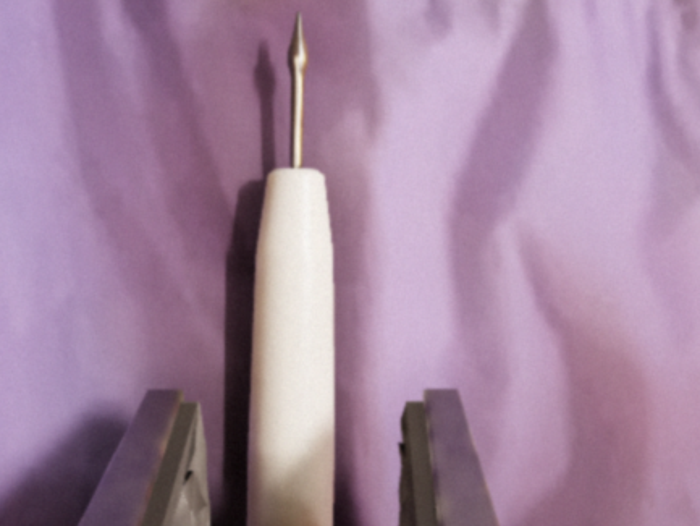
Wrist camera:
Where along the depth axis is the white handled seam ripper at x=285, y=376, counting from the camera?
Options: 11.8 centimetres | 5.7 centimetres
11.8 centimetres
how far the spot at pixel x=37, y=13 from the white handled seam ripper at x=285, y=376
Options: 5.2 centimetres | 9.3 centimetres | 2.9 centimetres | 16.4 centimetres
5.2 centimetres
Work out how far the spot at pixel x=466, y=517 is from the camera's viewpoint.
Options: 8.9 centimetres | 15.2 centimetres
8.9 centimetres
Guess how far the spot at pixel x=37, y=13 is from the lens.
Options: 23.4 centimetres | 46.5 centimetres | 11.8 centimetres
11.8 centimetres
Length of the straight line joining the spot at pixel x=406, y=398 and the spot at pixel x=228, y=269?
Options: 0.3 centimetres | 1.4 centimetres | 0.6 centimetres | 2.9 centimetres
2.9 centimetres
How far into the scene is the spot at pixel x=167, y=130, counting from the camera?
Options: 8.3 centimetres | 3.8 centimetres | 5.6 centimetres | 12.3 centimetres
12.3 centimetres
